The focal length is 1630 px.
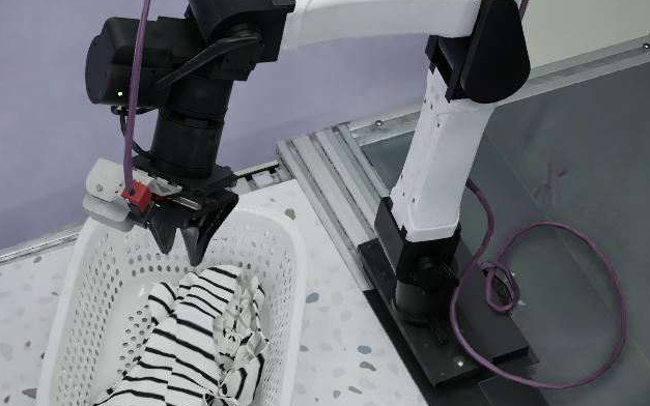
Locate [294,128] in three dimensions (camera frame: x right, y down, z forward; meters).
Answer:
(-0.035, -0.087, 1.924)

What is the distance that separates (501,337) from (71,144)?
510 millimetres

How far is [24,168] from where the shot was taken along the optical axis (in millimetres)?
1771

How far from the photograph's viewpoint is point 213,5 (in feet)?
4.325

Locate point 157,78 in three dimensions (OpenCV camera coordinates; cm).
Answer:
(-13.8, -10.3, 134.2)

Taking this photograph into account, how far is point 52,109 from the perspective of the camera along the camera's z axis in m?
1.732

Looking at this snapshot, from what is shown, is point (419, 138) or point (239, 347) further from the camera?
point (239, 347)

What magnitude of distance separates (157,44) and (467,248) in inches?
23.05

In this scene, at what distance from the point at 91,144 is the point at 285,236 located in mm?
255

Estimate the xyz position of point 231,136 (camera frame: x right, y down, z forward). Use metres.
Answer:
(-0.108, -0.077, 1.886)

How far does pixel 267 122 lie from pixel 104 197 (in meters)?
0.581

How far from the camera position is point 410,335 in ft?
5.620

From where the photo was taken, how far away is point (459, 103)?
147.6 cm

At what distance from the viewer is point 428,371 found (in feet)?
5.522

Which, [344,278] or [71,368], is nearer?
[71,368]

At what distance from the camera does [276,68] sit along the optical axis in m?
1.837

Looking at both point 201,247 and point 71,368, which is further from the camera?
point 71,368

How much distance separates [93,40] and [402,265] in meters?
0.432

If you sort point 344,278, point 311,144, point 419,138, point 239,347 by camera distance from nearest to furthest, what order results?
point 419,138 < point 239,347 < point 344,278 < point 311,144

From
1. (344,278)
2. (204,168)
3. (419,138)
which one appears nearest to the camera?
(204,168)

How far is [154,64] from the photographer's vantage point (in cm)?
133.9

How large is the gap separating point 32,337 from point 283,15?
0.571 meters

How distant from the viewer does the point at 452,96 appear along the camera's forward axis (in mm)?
1465
